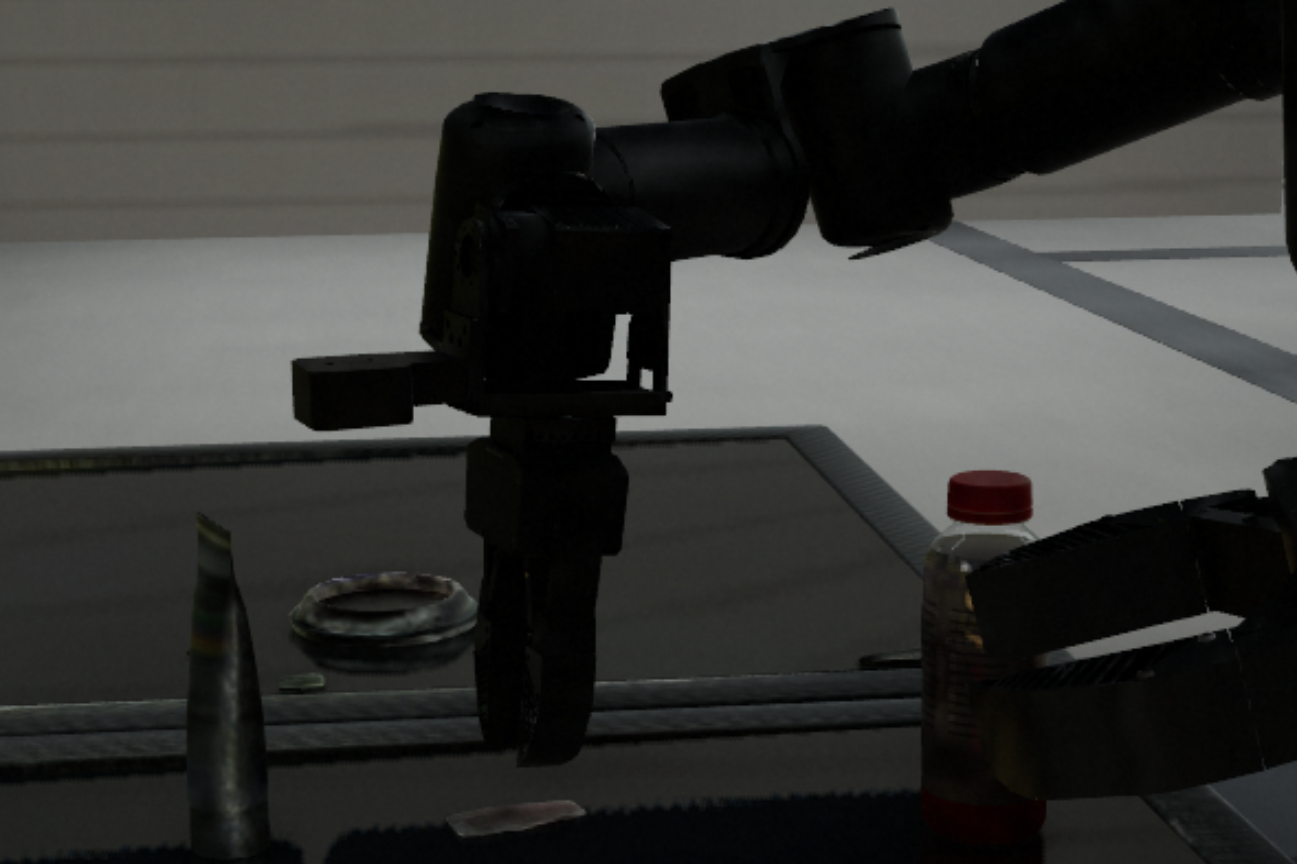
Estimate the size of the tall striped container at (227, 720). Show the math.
Physical span ≈ 16.0 cm
Edges: (217, 523), (230, 859)
Span in the image = √((230 − 217)² + (859 − 523)²) = 336 px
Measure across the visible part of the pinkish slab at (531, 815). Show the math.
Physical span ≈ 6.7 cm
Edges: (451, 825), (584, 810)
Span in the image = √((584 − 451)² + (825 − 810)²) = 134 px
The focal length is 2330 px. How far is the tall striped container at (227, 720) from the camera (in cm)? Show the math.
Distance from the camera = focal length × physical span ÷ span in the image = 2330 × 16.0 ÷ 336 = 111.0 cm
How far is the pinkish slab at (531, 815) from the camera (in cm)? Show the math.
Distance from the camera = focal length × physical span ÷ span in the image = 2330 × 6.7 ÷ 134 = 116.5 cm
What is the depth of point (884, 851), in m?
1.103
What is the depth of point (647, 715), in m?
1.296
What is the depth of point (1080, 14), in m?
1.229
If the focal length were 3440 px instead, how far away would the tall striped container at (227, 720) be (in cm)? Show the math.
Distance from the camera = focal length × physical span ÷ span in the image = 3440 × 16.0 ÷ 336 = 163.8 cm
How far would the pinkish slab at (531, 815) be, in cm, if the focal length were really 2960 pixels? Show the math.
Distance from the camera = focal length × physical span ÷ span in the image = 2960 × 6.7 ÷ 134 = 148.0 cm
